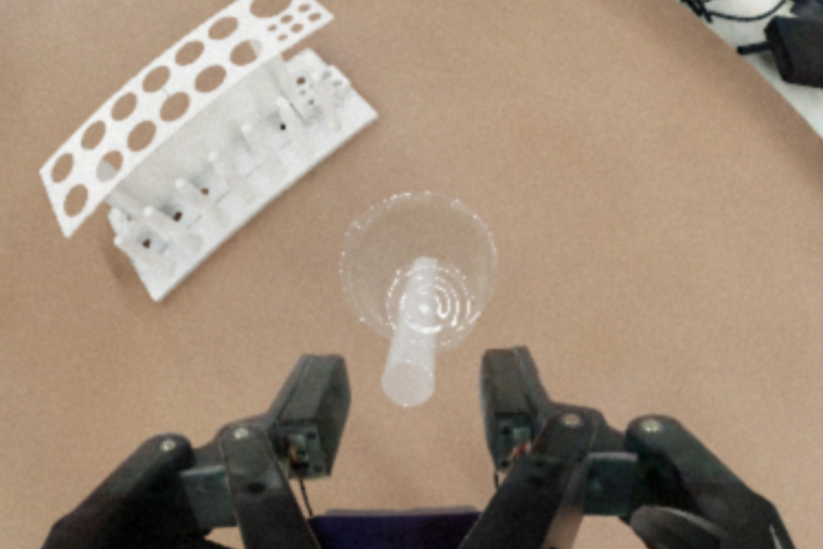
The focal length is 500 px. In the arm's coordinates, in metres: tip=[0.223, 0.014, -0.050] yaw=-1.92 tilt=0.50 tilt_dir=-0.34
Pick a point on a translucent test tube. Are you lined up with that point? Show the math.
Translucent test tube: at (409, 370)
Going straight down, the gripper lands at: (418, 375)
Offset right in the image: about -0.004 m
Offset up in the image: about 0.003 m
Image right, in the arm's axes = (cos(yaw), sin(yaw)) = (cos(-1.92), sin(-1.92)) = (-0.342, -0.940)
Image up, in the arm's axes = (-sin(yaw), cos(yaw)) = (0.940, -0.342)
Move = offset right * image right + offset up * image up = -0.004 * (-0.342, -0.940) + 0.003 * (0.940, -0.342) = (0.004, 0.003) m
Target = tip + move = (0.223, 0.014) + (0.004, 0.003) = (0.227, 0.017) m
Length of the move = sqrt(0.004^2 + 0.003^2) = 0.005 m
Lined up (within 0.02 m)? 0.005 < 0.02, so yes
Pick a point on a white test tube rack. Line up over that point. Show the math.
White test tube rack: at (244, 165)
Going straight down, the gripper lands at: (418, 375)
Offset right in the image: about -0.140 m
Offset up in the image: about 0.174 m
Image right, in the arm's axes = (cos(yaw), sin(yaw)) = (cos(-1.92), sin(-1.92)) = (-0.342, -0.940)
Image up, in the arm's axes = (-sin(yaw), cos(yaw)) = (0.940, -0.342)
Move = offset right * image right + offset up * image up = -0.140 * (-0.342, -0.940) + 0.174 * (0.940, -0.342) = (0.211, 0.072) m
Target = tip + move = (0.223, 0.014) + (0.211, 0.072) = (0.434, 0.086) m
Length of the move = sqrt(0.211^2 + 0.072^2) = 0.223 m
Already lined up (within 0.02 m)? 0.223 >= 0.02, so no
